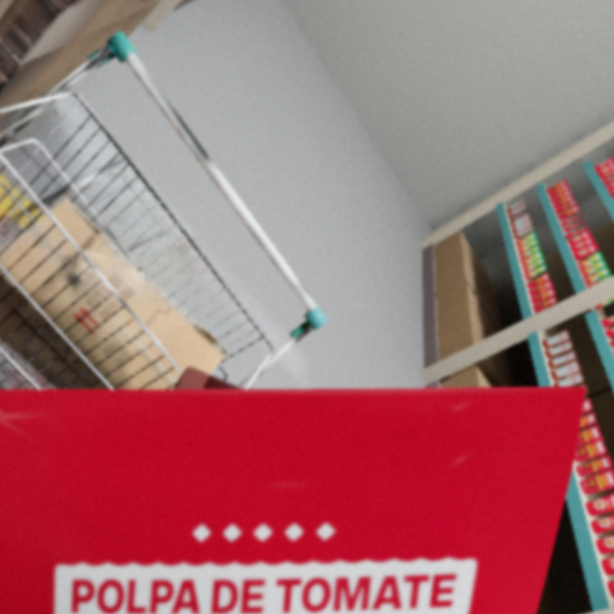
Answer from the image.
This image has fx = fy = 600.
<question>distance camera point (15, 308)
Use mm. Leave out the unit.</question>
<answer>1074</answer>
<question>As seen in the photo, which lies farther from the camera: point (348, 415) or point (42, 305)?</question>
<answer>point (42, 305)</answer>
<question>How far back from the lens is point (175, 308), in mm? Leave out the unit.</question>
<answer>1128</answer>
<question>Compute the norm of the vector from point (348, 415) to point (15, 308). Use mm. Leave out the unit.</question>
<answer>1107</answer>
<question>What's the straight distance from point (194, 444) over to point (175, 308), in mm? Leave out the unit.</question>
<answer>1053</answer>
